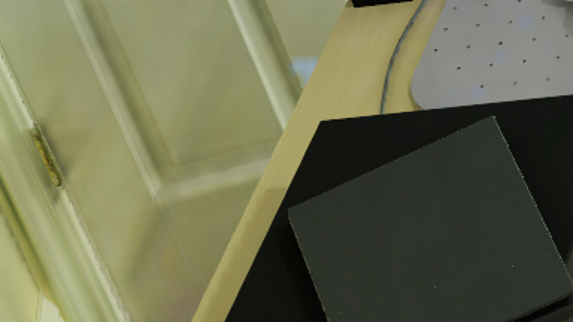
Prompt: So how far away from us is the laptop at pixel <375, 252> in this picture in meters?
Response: 4.51 meters.

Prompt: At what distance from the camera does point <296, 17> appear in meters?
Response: 5.98 meters.

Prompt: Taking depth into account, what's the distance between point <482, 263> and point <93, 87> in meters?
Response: 1.69 meters.

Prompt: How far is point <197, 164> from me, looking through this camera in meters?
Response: 6.13 meters.

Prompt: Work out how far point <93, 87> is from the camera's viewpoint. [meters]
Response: 6.05 meters.

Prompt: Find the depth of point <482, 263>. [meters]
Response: 4.43 meters.

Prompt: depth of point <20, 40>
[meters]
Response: 6.01 meters.

